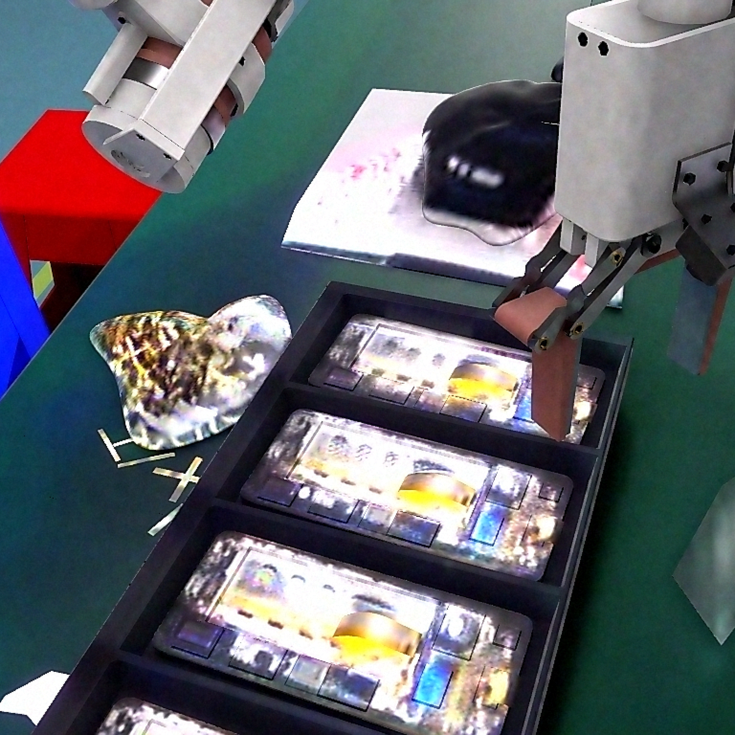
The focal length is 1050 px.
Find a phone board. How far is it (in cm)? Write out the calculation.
Position in the image: (319, 634)
Edge pixels: (179, 594), (517, 692)
Size in pixels = √((517 − 179)² + (692 − 594)²) = 352 px
Physical size ≈ 15.9 cm
Distance = focal length × physical size ÷ size in pixels = 1050 × 15.9 ÷ 352 = 47.4 cm
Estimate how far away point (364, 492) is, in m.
0.538
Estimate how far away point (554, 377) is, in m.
0.465
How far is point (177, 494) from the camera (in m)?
0.594
